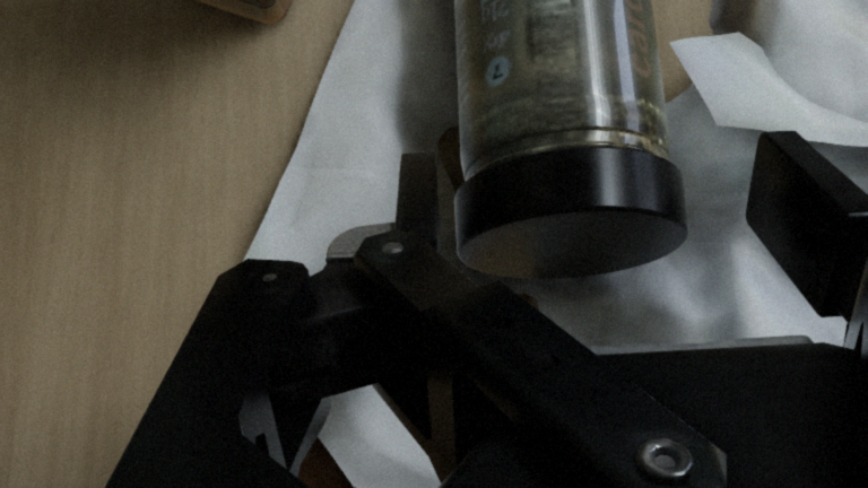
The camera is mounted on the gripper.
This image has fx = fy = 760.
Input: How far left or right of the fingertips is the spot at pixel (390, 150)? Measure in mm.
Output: Best guess: 45mm to the left.
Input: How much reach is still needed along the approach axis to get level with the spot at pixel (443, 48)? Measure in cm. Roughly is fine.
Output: Roughly 5cm.
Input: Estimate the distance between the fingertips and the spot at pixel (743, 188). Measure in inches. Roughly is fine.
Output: I estimate 2in.
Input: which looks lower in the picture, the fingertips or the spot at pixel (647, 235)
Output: The spot at pixel (647, 235) is lower in the picture.
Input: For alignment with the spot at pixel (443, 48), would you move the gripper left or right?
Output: For the spot at pixel (443, 48), it's left.
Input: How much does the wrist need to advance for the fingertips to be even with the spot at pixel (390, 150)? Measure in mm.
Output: Roughly 27mm.
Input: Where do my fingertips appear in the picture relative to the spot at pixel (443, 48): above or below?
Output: The fingertips appear below the spot at pixel (443, 48) in the picture.
